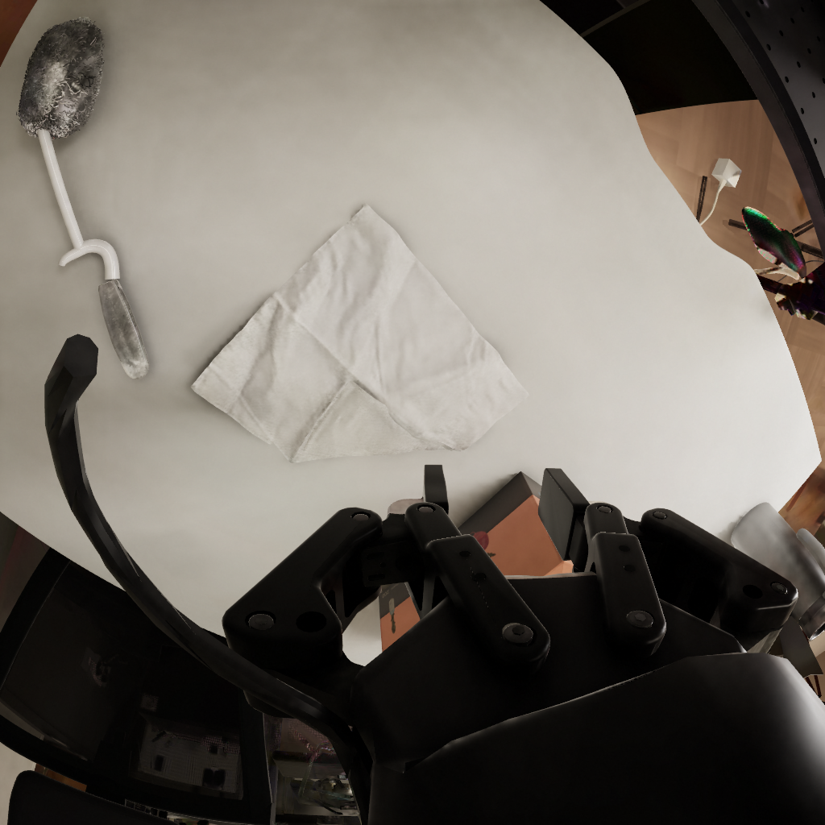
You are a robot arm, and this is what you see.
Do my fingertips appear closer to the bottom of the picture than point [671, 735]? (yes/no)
No
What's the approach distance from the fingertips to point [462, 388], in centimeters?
About 18 cm
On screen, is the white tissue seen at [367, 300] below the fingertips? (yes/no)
No
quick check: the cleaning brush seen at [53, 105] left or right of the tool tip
Left
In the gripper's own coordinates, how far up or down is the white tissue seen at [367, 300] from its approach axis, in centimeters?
Up 7 cm
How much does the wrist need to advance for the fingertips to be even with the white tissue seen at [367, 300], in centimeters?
About 16 cm
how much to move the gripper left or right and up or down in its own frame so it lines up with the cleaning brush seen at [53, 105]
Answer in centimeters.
Left 29 cm, up 24 cm
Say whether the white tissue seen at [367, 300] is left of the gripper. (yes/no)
Yes
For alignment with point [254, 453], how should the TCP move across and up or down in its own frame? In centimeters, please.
Left 18 cm, down 6 cm
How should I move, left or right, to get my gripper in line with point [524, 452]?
Right
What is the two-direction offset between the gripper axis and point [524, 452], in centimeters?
Right 8 cm, down 7 cm
